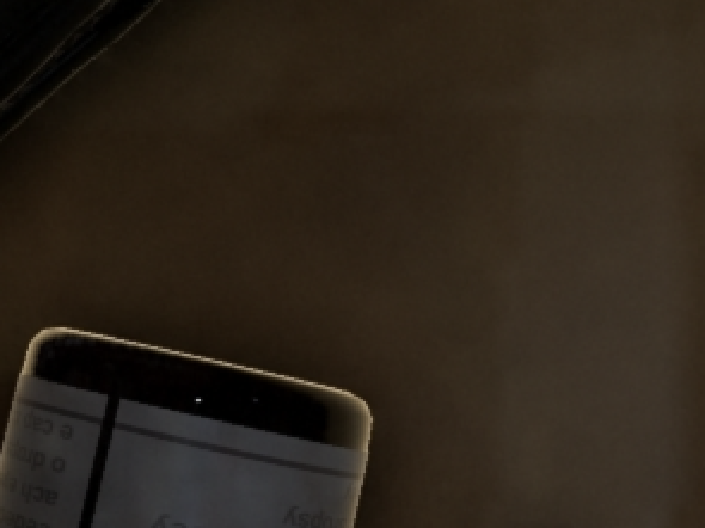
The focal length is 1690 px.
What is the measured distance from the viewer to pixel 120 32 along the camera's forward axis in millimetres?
136

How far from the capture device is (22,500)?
116 mm

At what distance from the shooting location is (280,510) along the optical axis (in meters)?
0.12

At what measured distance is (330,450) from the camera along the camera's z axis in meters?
0.12

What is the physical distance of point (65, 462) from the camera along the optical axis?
11.4 centimetres

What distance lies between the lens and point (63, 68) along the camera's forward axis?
135 mm

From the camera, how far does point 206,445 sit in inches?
4.43

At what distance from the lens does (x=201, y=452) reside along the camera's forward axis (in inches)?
4.42
